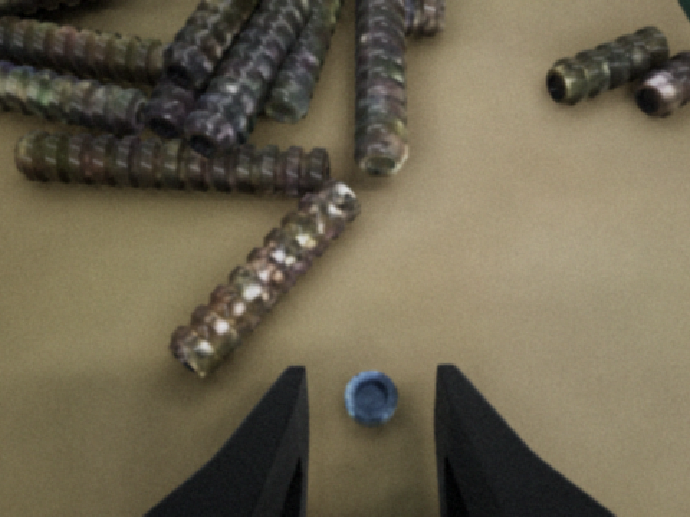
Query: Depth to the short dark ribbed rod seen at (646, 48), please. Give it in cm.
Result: Approximately 16 cm
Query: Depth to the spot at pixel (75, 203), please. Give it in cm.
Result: Approximately 16 cm
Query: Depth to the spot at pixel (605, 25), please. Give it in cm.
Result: Approximately 18 cm
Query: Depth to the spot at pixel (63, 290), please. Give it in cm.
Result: Approximately 15 cm
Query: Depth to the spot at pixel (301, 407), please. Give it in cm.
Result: Approximately 10 cm
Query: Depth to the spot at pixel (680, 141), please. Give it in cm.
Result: Approximately 16 cm
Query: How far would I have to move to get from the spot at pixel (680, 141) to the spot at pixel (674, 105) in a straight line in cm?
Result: Approximately 1 cm
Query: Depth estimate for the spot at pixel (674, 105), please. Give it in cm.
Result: Approximately 16 cm
